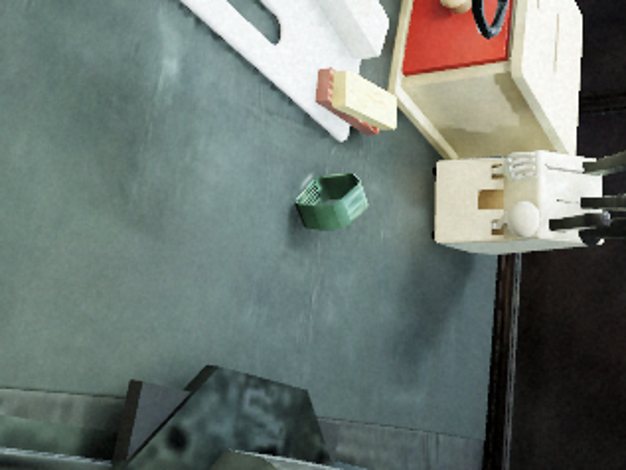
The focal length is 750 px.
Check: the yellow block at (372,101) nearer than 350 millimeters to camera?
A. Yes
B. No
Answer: B. No
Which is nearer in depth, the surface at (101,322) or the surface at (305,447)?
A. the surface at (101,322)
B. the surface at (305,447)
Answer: A. the surface at (101,322)
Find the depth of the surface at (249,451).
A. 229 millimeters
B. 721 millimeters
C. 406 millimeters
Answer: C. 406 millimeters
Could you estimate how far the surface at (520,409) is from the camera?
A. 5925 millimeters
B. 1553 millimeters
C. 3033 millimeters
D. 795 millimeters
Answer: D. 795 millimeters
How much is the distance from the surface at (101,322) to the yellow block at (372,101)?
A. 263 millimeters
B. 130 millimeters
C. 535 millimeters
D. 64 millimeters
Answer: A. 263 millimeters
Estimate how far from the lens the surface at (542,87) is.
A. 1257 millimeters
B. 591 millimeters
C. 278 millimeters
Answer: B. 591 millimeters
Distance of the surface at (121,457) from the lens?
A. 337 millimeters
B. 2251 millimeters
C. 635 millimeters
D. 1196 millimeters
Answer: A. 337 millimeters
